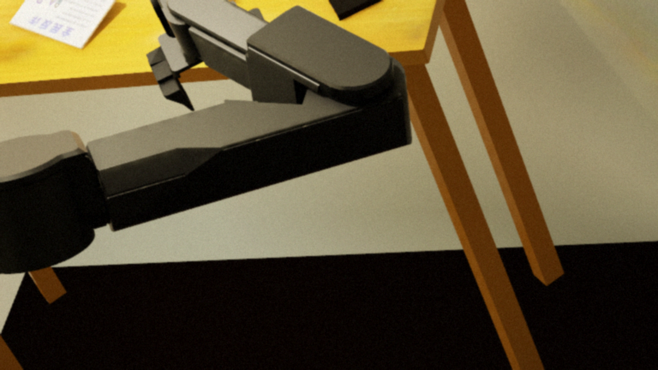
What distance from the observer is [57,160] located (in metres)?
2.10

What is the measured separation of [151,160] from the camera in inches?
83.72

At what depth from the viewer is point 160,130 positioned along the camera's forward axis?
7.073 ft

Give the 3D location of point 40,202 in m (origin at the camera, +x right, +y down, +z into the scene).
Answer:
(-0.287, 0.018, 2.089)

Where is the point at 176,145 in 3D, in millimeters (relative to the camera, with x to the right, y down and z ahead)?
(-155, -41, 2135)

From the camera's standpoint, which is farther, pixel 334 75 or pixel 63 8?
pixel 63 8

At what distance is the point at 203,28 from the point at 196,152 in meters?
0.22

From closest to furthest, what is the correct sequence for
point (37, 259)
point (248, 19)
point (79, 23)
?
point (37, 259)
point (248, 19)
point (79, 23)

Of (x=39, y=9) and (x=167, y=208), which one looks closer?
(x=167, y=208)

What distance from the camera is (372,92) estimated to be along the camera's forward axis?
2151mm

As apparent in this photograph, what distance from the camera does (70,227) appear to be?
211.6 centimetres

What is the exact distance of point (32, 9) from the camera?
292.9cm

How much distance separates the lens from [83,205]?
6.963ft

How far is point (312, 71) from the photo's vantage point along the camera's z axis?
217.1cm

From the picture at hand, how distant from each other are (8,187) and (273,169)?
0.28 m

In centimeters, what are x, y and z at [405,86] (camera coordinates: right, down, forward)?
(8.0, -10.2, 218.0)

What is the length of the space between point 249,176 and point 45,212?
21.4 centimetres

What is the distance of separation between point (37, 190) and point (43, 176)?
0.051 ft

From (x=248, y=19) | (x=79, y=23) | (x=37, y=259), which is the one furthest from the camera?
(x=79, y=23)

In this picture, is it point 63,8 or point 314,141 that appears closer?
point 314,141

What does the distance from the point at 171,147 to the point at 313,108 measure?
0.497 feet

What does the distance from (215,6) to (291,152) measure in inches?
9.54

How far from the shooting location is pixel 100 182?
2.12 metres
